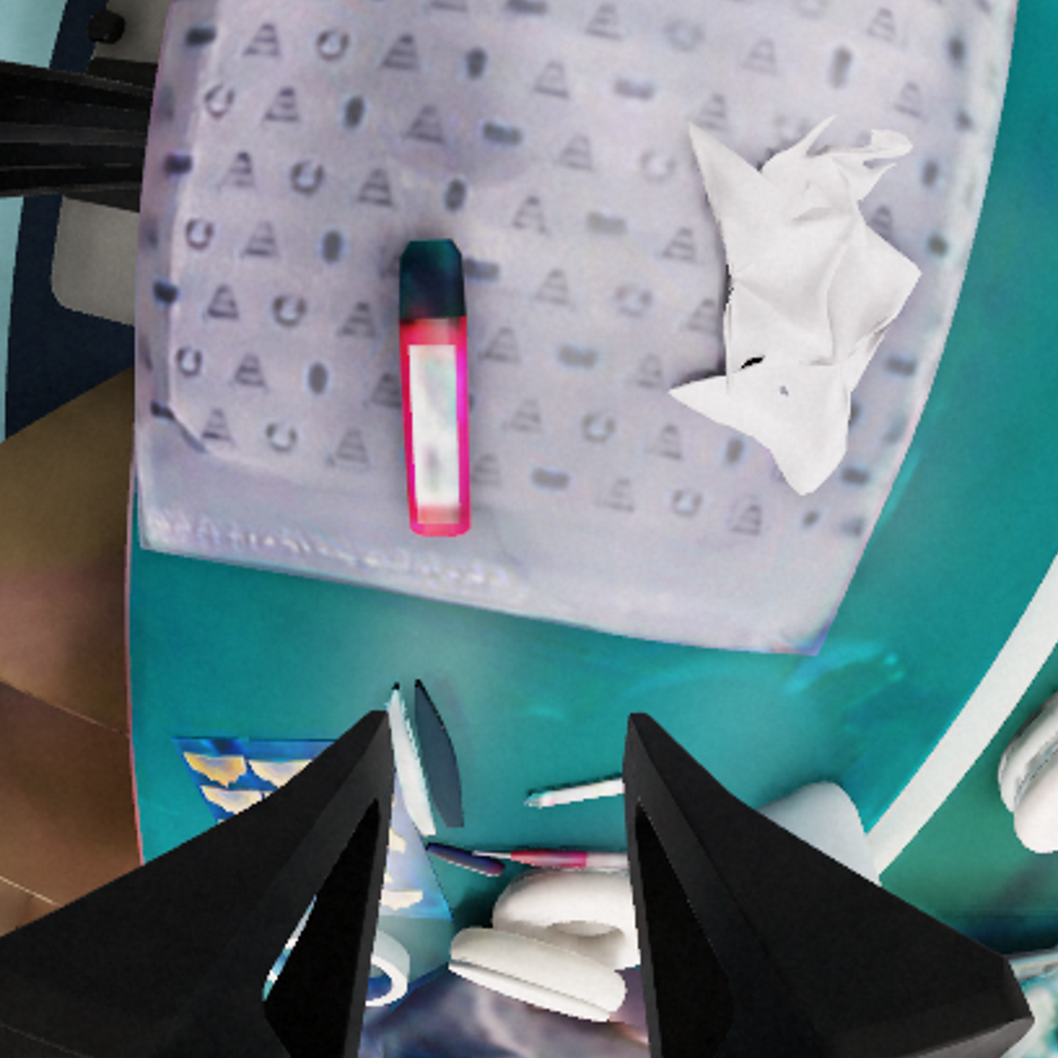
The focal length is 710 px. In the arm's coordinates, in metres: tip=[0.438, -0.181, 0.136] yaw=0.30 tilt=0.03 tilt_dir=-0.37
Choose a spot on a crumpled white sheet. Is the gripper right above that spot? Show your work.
Crumpled white sheet: pixel (776, 242)
Going straight down, the gripper lands at: (508, 475)
Error right in the image: about 0.073 m
Error up in the image: about 0.074 m
Image right, in the arm's axes = (cos(yaw), sin(yaw)) = (cos(0.30), sin(0.30)) = (0.955, 0.296)
Image up, in the arm's axes = (-sin(yaw), cos(yaw)) = (-0.296, 0.955)
Move = error right * image right + error up * image up = 0.073 * (0.955, 0.296) + 0.074 * (-0.296, 0.955) = (0.048, 0.092) m
New position = tip + move = (0.438, -0.181) + (0.048, 0.092) = (0.486, -0.089) m
Length of the move = sqrt(0.048^2 + 0.092^2) = 0.104 m
Lined up (within 0.02 m)? 0.104 >= 0.02, so no
